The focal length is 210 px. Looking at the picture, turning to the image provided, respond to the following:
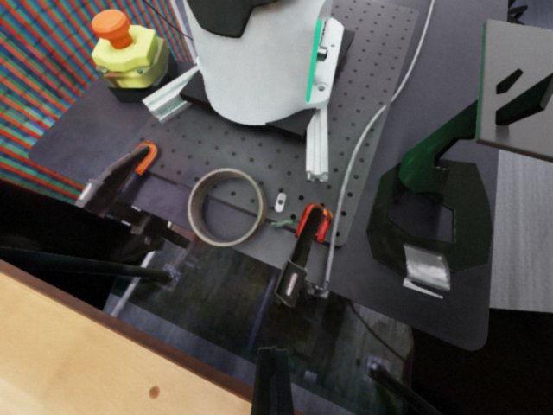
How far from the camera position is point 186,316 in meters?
0.971

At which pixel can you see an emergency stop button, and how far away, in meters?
(129,76), 0.276 meters

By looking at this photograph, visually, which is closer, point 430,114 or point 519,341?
point 430,114

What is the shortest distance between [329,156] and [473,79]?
0.275 meters

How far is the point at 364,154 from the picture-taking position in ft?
0.851

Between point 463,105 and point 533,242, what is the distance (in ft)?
4.312

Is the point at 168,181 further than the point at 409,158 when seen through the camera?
Yes

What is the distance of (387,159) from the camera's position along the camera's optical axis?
27.0 cm

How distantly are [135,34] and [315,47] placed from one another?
10.45 inches

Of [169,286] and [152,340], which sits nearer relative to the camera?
[152,340]

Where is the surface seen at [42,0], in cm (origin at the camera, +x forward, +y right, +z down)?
(57.4, -65.0, -57.6)

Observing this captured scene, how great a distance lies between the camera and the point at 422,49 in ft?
1.133

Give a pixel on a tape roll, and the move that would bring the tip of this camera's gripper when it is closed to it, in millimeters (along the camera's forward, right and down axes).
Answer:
(198, 196), offset (151, -86, -75)

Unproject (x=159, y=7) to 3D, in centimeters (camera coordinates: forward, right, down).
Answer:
(88.2, -50.0, -85.4)

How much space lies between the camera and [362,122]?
0.278 meters

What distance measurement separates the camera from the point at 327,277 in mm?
199

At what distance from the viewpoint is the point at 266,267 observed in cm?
104.1

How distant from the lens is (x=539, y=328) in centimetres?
46.3

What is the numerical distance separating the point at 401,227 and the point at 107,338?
0.315 metres
